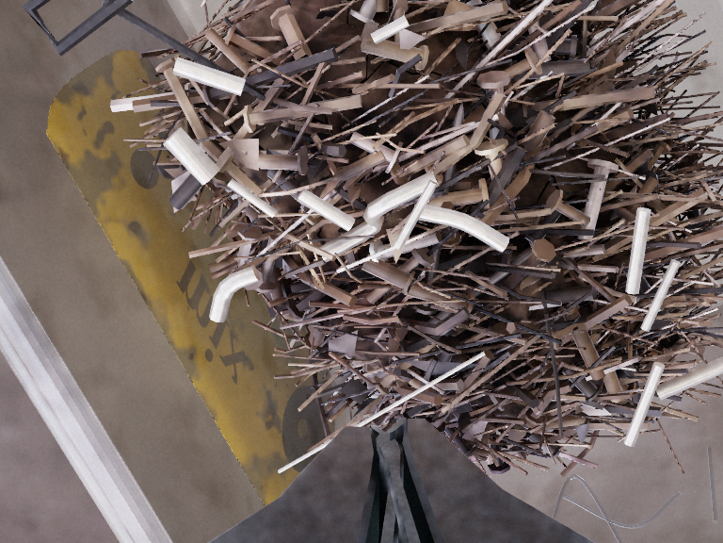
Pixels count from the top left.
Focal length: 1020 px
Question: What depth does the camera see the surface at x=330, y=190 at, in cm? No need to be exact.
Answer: Around 17 cm

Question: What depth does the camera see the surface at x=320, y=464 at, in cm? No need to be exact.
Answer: Around 10 cm

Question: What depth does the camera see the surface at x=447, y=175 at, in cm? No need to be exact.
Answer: Around 18 cm

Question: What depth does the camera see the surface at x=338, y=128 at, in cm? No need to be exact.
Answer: Around 17 cm

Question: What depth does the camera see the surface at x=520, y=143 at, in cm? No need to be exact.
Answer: Around 17 cm

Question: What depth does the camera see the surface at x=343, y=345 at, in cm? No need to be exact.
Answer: Around 20 cm

